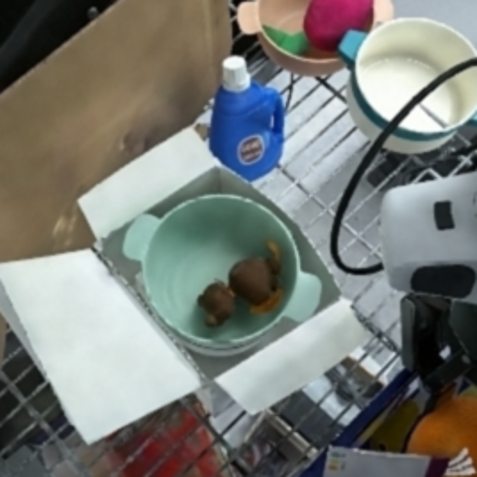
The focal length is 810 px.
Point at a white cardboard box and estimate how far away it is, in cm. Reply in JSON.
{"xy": [90, 374], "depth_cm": 52.6}
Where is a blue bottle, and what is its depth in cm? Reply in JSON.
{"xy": [243, 115], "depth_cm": 72.3}
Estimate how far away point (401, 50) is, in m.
0.837
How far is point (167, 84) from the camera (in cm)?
72.9
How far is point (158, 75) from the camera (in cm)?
71.0
